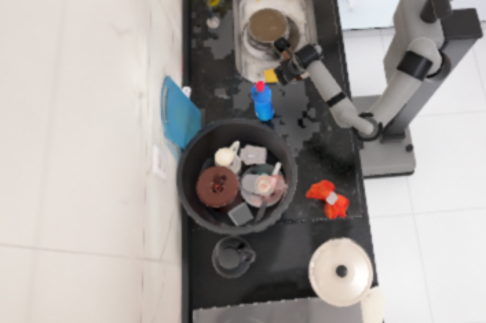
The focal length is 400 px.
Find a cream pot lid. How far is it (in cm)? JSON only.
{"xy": [349, 281], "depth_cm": 114.7}
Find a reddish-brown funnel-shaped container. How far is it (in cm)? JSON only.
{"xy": [219, 193], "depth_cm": 126.2}
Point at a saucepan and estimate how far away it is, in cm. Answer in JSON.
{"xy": [267, 25], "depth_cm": 174.2}
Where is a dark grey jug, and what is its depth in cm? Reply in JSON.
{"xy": [247, 254], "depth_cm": 120.7}
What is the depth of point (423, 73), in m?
1.14
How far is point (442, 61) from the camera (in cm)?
118.9
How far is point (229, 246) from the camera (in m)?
1.19
